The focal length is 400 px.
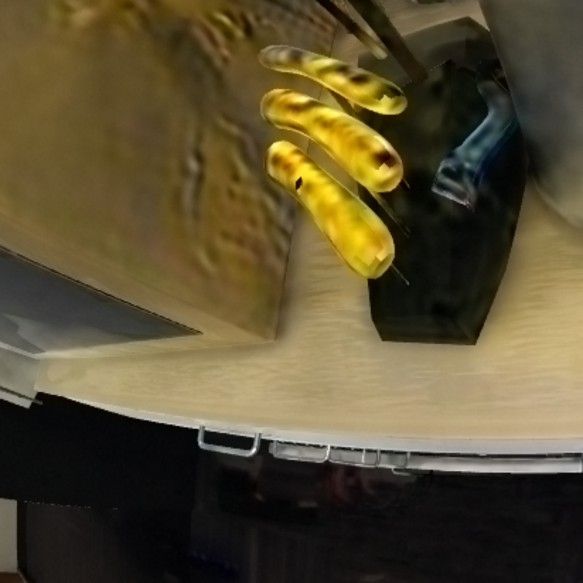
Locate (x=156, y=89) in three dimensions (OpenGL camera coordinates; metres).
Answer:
(-0.080, 0.114, -0.201)

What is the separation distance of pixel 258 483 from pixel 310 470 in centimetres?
23.4

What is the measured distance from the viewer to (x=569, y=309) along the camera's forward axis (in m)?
0.15

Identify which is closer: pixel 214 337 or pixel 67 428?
pixel 214 337

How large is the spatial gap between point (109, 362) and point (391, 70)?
39.4 cm

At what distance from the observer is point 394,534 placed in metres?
0.93

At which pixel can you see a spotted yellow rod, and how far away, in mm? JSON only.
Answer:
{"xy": [351, 214], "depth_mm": 107}

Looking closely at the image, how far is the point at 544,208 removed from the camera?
180 mm

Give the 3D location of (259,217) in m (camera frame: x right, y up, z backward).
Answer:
(-0.022, 0.049, -0.262)

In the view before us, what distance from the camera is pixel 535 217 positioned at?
181mm

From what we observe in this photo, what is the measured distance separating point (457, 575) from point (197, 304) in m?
1.02

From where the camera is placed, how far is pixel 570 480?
0.70 metres

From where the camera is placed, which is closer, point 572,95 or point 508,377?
point 572,95

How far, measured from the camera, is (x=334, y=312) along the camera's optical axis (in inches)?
9.53

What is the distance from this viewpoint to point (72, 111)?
16.0cm

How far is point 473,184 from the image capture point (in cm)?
16.4

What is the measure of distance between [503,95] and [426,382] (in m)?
0.15

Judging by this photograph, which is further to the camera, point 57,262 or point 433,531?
point 433,531
